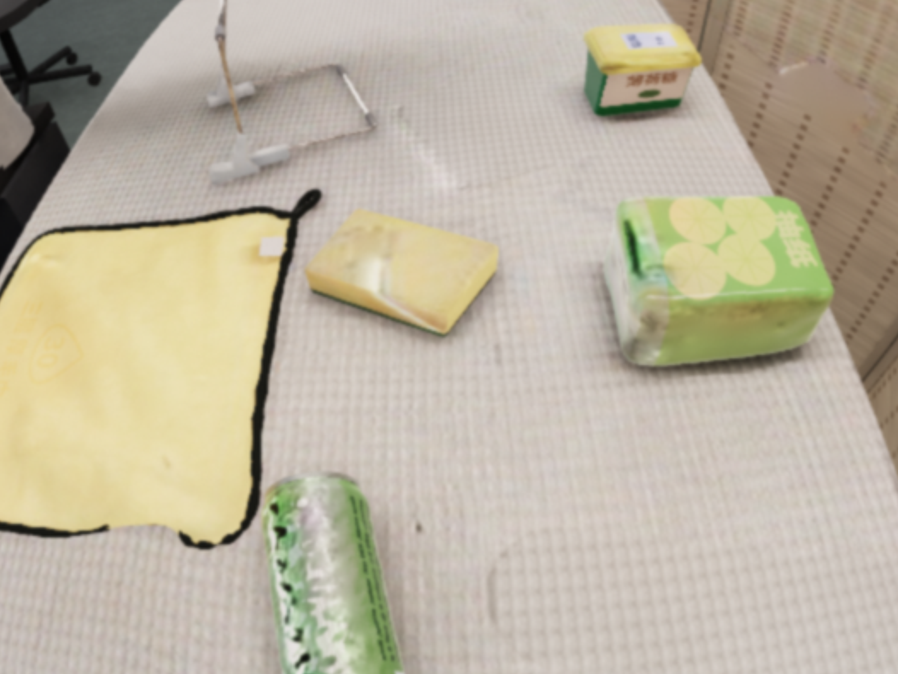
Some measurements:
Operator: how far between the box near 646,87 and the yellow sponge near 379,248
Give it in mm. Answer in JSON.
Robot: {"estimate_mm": 296}
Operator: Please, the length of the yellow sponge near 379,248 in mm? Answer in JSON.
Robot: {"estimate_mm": 114}
